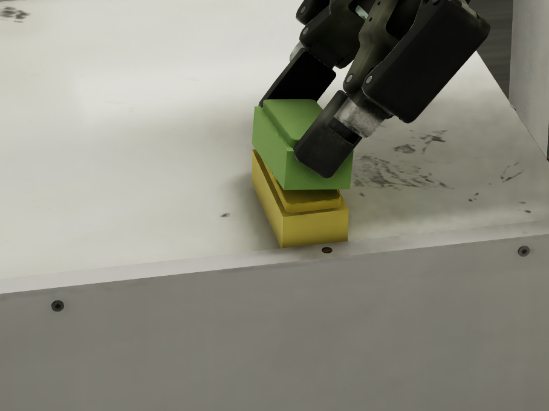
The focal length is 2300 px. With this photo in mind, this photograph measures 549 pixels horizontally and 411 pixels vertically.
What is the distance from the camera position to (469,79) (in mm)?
1228

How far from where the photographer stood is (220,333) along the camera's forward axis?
1083mm

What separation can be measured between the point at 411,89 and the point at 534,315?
15.6 cm

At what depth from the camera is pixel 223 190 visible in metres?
1.13

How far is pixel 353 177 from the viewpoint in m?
1.14

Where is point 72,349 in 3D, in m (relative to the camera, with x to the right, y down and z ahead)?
(-0.094, 0.067, 1.069)

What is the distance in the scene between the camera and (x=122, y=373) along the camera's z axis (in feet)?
3.55

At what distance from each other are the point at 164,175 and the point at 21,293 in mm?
125

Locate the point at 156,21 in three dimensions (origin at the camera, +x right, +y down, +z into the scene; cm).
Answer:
(-6.5, -10.3, 128.1)

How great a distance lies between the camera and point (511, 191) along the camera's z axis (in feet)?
3.71

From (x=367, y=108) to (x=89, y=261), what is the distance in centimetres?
15.0

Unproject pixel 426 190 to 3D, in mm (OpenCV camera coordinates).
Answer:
(75, -7, 1131)

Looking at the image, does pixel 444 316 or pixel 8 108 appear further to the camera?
pixel 8 108

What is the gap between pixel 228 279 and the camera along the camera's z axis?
42.05 inches

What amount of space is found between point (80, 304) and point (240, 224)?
93mm

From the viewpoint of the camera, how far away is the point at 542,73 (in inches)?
72.63

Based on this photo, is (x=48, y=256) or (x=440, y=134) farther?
(x=440, y=134)

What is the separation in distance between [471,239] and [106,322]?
177 millimetres

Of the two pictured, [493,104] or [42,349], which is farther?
[493,104]

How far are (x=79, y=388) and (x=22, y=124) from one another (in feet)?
0.55

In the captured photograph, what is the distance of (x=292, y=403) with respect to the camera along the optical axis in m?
1.11
